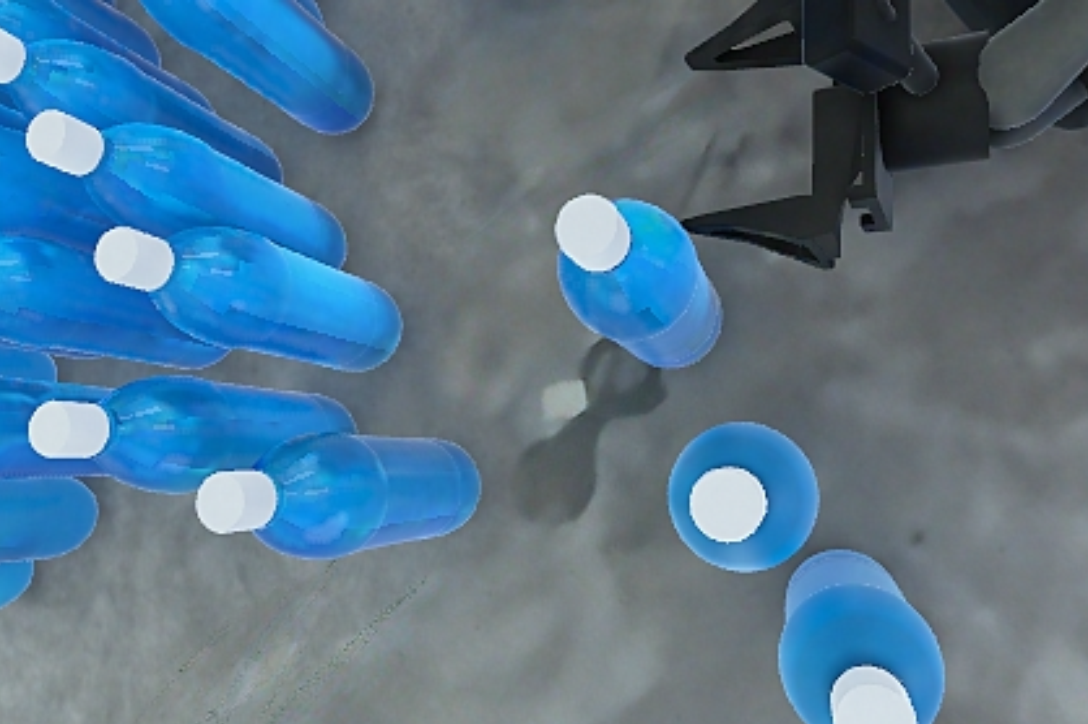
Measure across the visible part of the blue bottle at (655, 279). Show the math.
Physical size: about 6.8 cm
Edge pixels: (599, 333), (692, 244)
Apparent size = sqrt((692 - 599)^2 + (333 - 244)^2) = 129 px
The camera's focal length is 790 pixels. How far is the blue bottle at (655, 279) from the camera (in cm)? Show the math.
Depth = focal length * physical size / apparent size = 790 * 6.8 / 129 = 41.6 cm
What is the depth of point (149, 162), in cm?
48.8
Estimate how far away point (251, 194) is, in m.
0.561
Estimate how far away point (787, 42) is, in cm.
42.6
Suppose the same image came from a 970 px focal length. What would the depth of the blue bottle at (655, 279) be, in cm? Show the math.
Depth = focal length * physical size / apparent size = 970 * 6.8 / 129 = 51.1 cm
